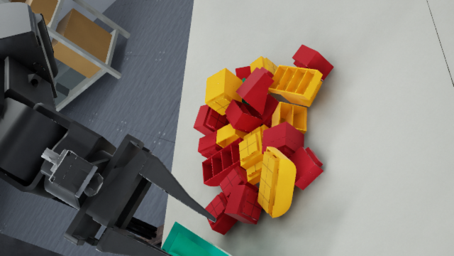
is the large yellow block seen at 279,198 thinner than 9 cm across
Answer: yes
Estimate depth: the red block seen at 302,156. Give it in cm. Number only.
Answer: 47.9
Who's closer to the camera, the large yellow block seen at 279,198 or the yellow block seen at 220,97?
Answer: large yellow block
